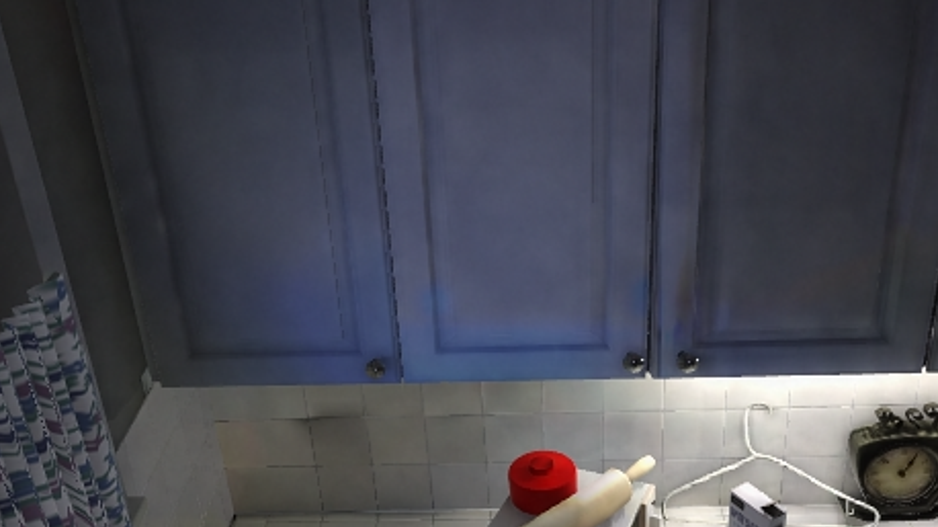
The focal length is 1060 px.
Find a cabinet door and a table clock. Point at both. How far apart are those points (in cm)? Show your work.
Cabinet door: pixel (560, 111), depth ≈ 141.4 cm
Table clock: pixel (891, 482), depth ≈ 192.8 cm
Gap across the image ≈ 88.0 cm
Depth gap = 192.8 - 141.4 = 51.4 cm
Total distance = √(gap across the image² + depth gap²) = √(88.0² + 51.4²) = 101.9 cm
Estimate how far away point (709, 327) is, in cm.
154.9
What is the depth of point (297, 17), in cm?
138.7
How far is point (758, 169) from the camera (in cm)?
142.6
